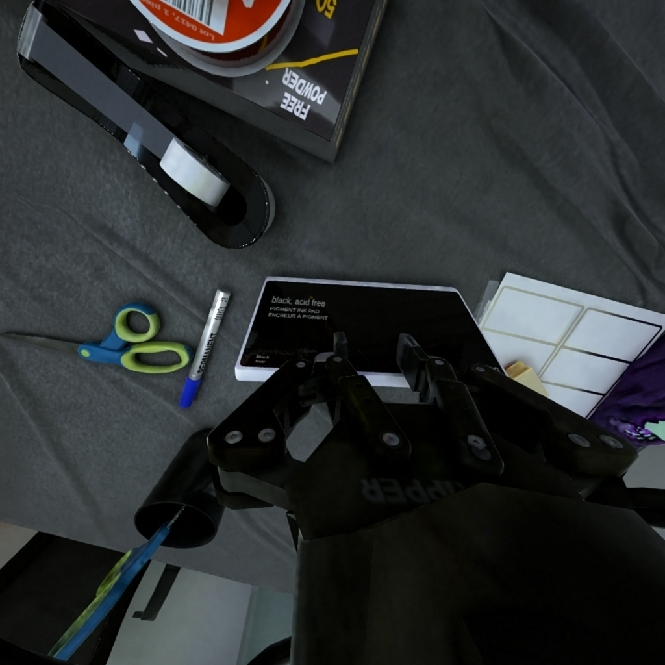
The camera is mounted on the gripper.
The up/down offset of the black tape dispenser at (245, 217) from the tool axis, in the gripper's frame, is 0.083 m up.
Aiming the tool tip at the spot at (633, 113) without moving forward requires 0.222 m right and 0.164 m up.
Seen from the hand camera, aiming at the spot at (495, 243) calls for a shift up.
The Euclidean distance from the gripper fingertips to the silver marker @ (210, 333) is 0.187 m.
From the end effector fingertips to the spot at (608, 330) it is 0.316 m.
The remaining forward travel before the fingers are even with the black tape dispenser is 0.042 m.
The remaining forward travel before the fingers are even with the spot at (633, 113) is 0.095 m.
Looking through the camera, the spot at (495, 243) is about 0.246 m away.
